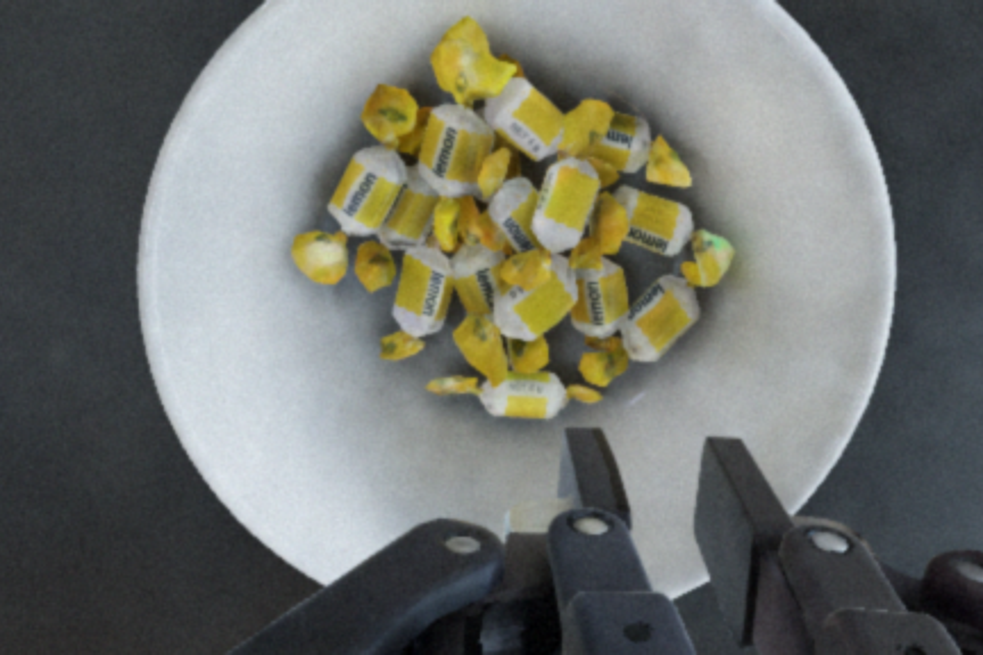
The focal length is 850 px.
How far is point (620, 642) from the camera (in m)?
0.087
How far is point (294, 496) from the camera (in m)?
0.208
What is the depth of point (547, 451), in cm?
25.5
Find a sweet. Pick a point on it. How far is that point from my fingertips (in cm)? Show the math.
Where the fingertips would meet: at (648, 477), depth ~ 16.6 cm
Sweet: at (579, 178), depth ~ 22.2 cm
Ahead = object depth - fingertip depth = 22.2 - 16.6 = 5.6 cm
Right of the fingertips ~ -0.9 cm
Down from the fingertips ~ -6.8 cm
Straight-line distance = sqrt(ahead**2 + right**2 + down**2) = sqrt(5.6**2 + (-0.9)**2 + (-6.8)**2) = 8.9 cm
